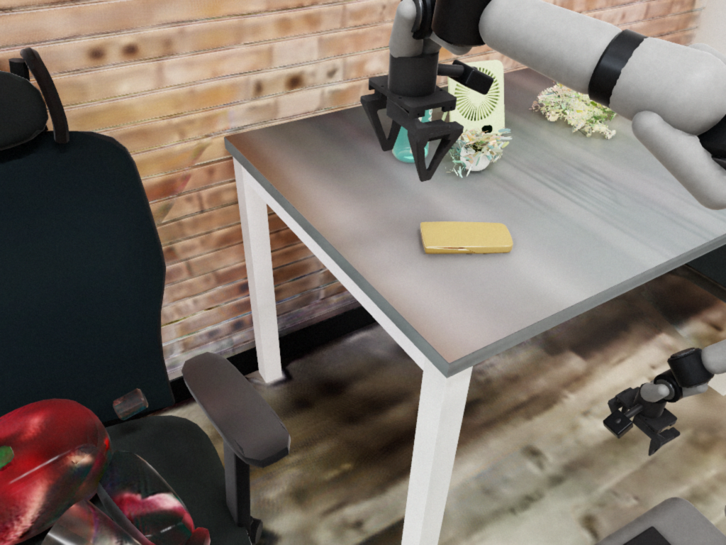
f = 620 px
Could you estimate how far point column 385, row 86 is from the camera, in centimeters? 74
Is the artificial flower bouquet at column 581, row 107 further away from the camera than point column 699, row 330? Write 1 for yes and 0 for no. 0
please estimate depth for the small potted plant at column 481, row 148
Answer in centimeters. 127
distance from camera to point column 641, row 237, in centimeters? 110
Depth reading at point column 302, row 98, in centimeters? 145
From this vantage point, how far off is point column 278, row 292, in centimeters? 173
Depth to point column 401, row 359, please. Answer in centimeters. 190
